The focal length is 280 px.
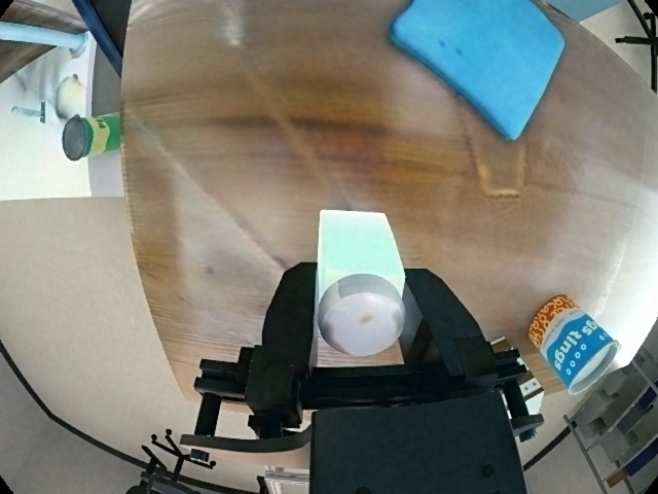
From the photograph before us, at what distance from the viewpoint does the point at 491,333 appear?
226mm

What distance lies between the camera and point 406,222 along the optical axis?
181mm

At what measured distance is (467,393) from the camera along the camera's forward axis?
0.164 ft

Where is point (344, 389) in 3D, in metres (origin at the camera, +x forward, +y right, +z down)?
(0.066, 0.004, 0.037)

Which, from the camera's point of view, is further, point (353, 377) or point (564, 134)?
point (564, 134)

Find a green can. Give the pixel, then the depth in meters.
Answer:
(79, 134), 0.225 meters

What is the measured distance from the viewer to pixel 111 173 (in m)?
0.325

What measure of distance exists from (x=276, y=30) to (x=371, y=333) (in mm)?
172

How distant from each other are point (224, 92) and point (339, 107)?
73mm

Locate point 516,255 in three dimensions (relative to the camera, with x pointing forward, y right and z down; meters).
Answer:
(0.192, 0.155, 0.007)

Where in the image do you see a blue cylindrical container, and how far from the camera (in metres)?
(556, 326), 0.187 metres

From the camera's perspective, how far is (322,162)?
0.166 meters

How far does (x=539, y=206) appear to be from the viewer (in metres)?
0.174

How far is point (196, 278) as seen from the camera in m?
0.200

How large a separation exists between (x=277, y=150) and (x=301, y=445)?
0.158m

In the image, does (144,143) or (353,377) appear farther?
(144,143)

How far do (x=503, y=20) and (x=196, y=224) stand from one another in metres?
0.259

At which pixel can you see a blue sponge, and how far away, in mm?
[476,50], 123 mm

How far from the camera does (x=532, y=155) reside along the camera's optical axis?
6.24 inches
